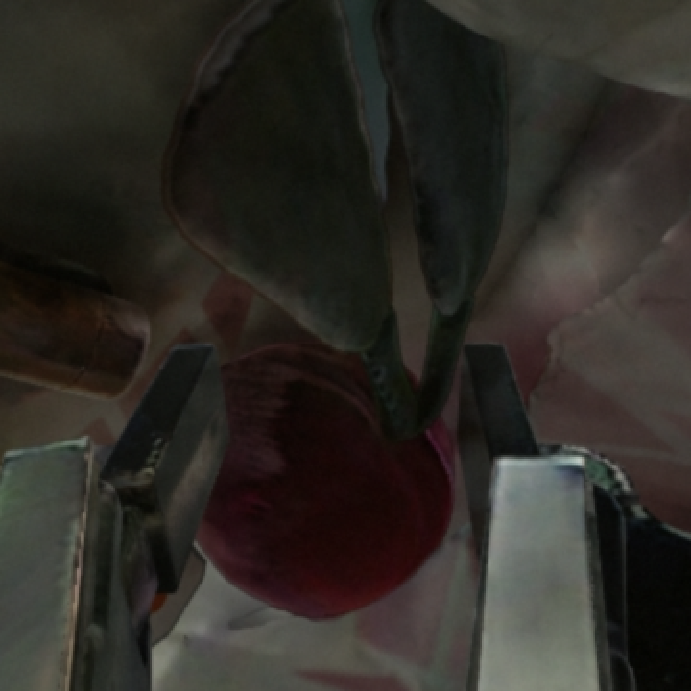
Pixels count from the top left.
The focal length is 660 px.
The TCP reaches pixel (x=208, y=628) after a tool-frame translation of 54 millimeters left, 133 millimeters down and 49 millimeters forward.
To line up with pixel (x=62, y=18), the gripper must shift left.
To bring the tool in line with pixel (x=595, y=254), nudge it right.
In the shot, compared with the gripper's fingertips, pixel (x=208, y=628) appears lower.
